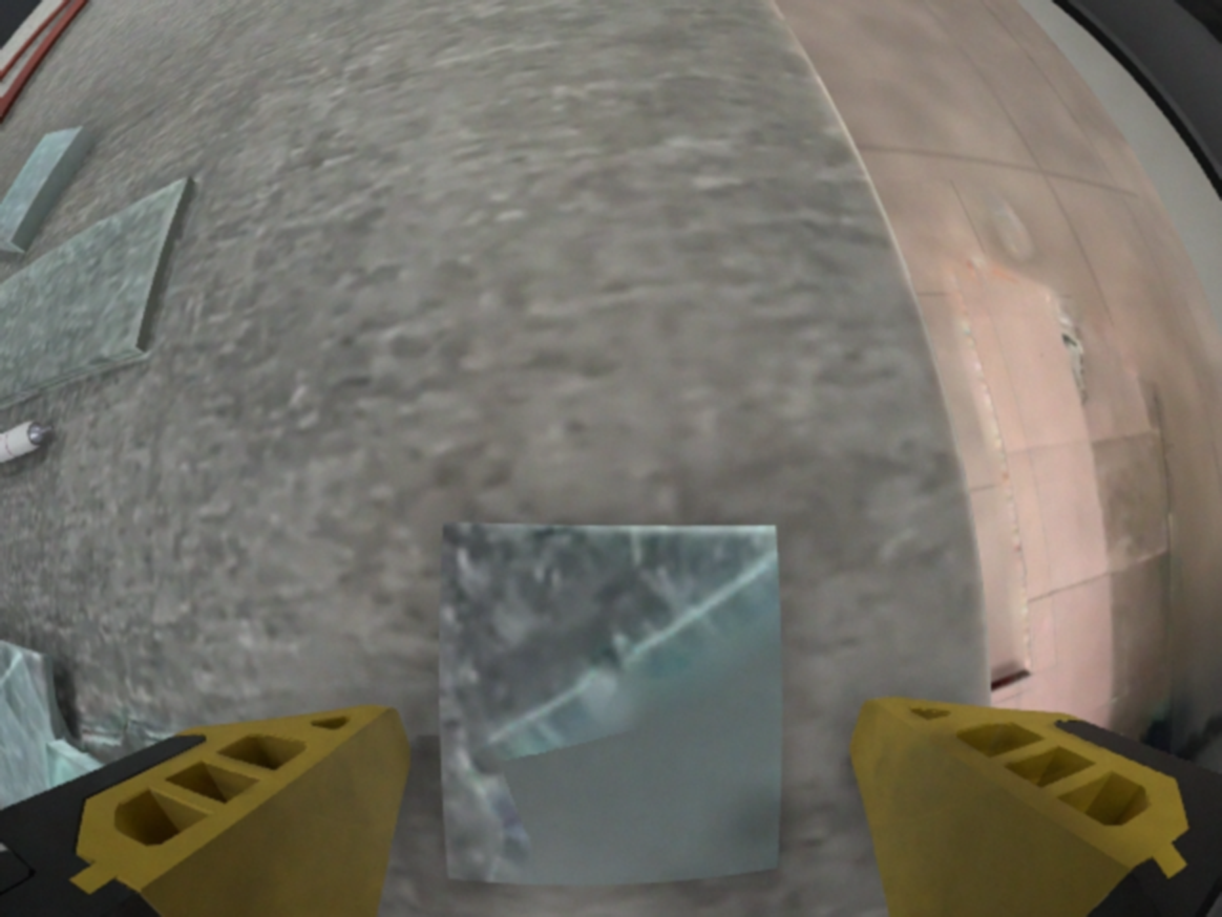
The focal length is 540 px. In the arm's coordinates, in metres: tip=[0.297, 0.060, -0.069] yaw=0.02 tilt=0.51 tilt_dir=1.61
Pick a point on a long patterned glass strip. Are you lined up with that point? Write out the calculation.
Long patterned glass strip: pixel (48, 319)
Where the gripper would land: (631, 735)
Gap right in the picture: about -0.211 m
Gap up in the picture: about 0.106 m
Picture right, in the arm's axes = (cos(yaw), sin(yaw)) = (cos(0.02), sin(0.02)) = (1.000, 0.020)
Picture up, in the arm's axes = (-sin(yaw), cos(yaw)) = (-0.020, 1.000)
Move = gap right * picture right + gap up * picture up = -0.211 * (1.000, 0.020) + 0.106 * (-0.020, 1.000) = (-0.213, 0.102) m
Goal = tip + move = (0.297, 0.060) + (-0.213, 0.102) = (0.084, 0.162) m
Distance to move = sqrt((-0.213)^2 + 0.102^2) = 0.236 m
Lined up (within 0.02 m)? 0.236 >= 0.02, so no
